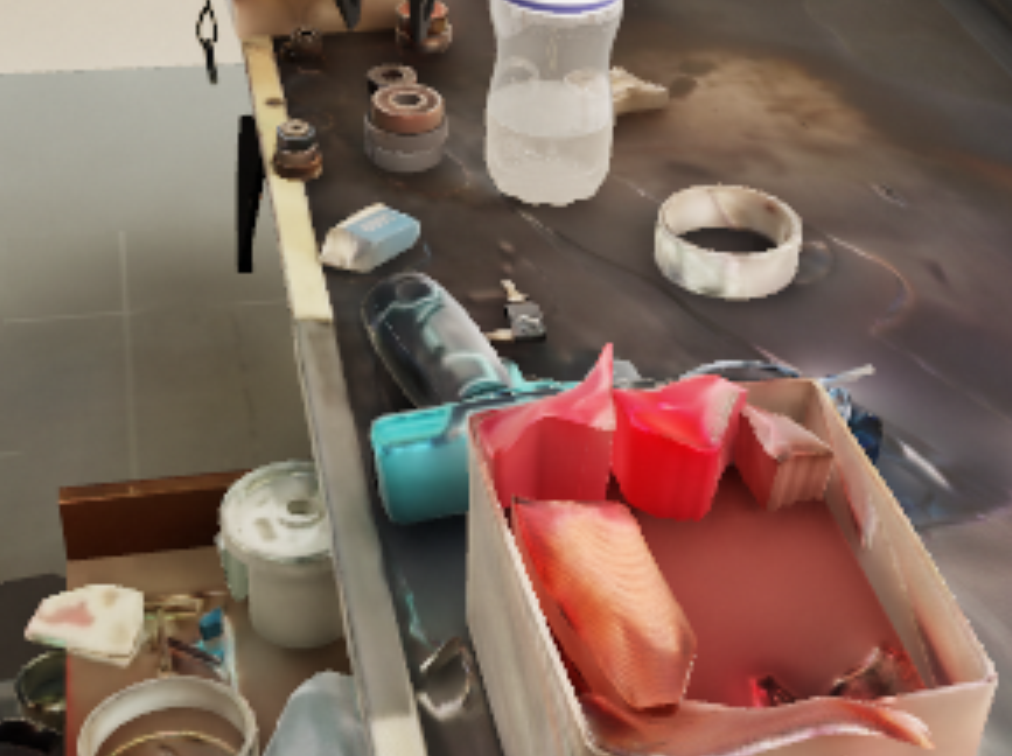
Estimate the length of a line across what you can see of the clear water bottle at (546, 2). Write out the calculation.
True size: about 7.9 cm
Opposite edges: (490, 0), (622, 6)
Size in the image = sqrt((622 - 490)^2 + (6 - 0)^2) = 132 px
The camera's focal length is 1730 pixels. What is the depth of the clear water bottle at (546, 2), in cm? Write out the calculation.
Depth = focal length * true size / size in the image = 1730 * 7.9 / 132 = 103.5 cm
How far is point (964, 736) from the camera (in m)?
0.636
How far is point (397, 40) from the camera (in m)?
1.287
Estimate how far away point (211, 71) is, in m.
1.690
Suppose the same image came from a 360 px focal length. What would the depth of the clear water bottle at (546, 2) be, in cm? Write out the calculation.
Depth = focal length * true size / size in the image = 360 * 7.9 / 132 = 21.5 cm
